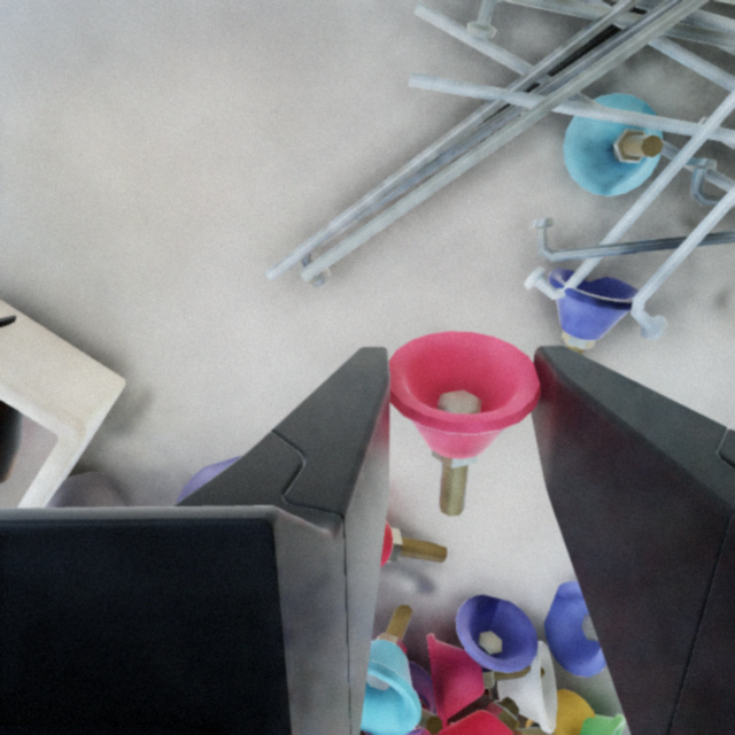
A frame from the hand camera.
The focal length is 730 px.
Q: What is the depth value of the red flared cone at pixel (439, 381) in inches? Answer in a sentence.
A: The red flared cone at pixel (439, 381) sits about 4.5 inches away.
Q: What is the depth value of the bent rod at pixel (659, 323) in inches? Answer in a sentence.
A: The bent rod at pixel (659, 323) sits about 5.8 inches away.
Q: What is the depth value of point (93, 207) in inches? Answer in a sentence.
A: Point (93, 207) sits about 6.6 inches away.
